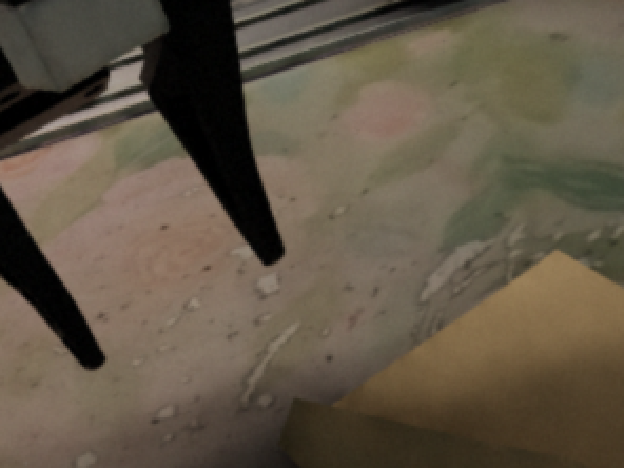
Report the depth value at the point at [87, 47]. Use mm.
299 mm
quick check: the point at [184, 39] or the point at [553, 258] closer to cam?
the point at [184, 39]
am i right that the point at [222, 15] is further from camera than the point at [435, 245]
nope
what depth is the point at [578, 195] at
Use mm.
474 mm
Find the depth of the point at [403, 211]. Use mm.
497 mm
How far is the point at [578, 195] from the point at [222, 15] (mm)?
155 mm
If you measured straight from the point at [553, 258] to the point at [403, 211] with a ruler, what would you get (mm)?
67 mm
